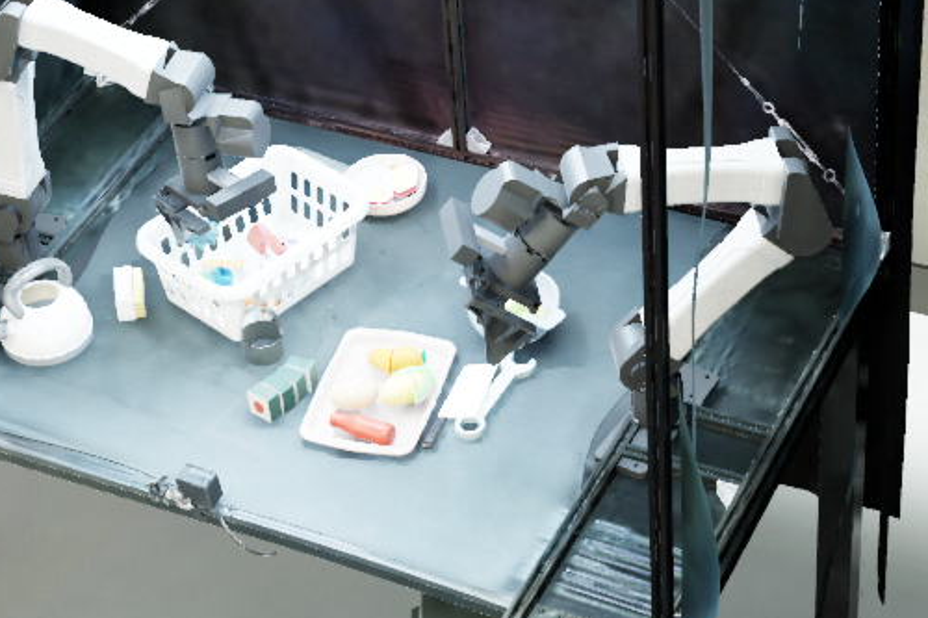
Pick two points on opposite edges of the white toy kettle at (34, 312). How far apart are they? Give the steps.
Real size ~ 13.5 cm
Opposite edges: (16, 273), (59, 363)
Apparent size = sqrt((59 - 16)**2 + (363 - 273)**2) = 100 px
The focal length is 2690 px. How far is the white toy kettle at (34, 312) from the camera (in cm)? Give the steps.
Depth = focal length * real size / apparent size = 2690 * 13.5 / 100 = 363.1 cm
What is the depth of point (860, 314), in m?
3.416
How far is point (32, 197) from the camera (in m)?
3.570
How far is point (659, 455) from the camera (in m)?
2.819
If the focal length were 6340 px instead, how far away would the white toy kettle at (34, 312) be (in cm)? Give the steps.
Depth = focal length * real size / apparent size = 6340 * 13.5 / 100 = 855.9 cm
